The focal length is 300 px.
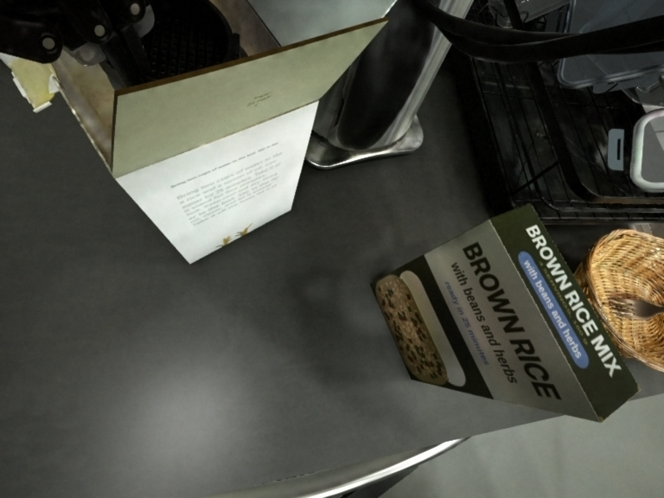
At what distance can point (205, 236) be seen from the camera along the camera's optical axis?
24.5 centimetres

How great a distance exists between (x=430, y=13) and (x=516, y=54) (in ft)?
0.223

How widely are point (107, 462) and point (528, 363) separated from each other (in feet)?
0.972

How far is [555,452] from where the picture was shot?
47.66 inches

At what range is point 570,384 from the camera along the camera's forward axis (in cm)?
13.9

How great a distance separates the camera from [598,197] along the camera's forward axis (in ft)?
0.826

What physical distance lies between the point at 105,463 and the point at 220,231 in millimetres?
193

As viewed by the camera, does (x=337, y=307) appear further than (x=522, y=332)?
Yes

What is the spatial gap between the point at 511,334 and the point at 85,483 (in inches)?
12.13

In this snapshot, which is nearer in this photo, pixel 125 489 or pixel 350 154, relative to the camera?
pixel 125 489

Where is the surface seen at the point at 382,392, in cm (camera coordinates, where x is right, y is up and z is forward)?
(4.8, -13.7, 28.4)

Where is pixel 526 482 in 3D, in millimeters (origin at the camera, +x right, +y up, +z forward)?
(749, -899, 1148)

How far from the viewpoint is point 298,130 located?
0.622 feet

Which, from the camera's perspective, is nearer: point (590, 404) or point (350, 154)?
point (590, 404)

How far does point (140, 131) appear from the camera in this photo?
0.309ft

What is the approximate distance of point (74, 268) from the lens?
255 millimetres

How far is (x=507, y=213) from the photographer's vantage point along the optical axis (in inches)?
6.16
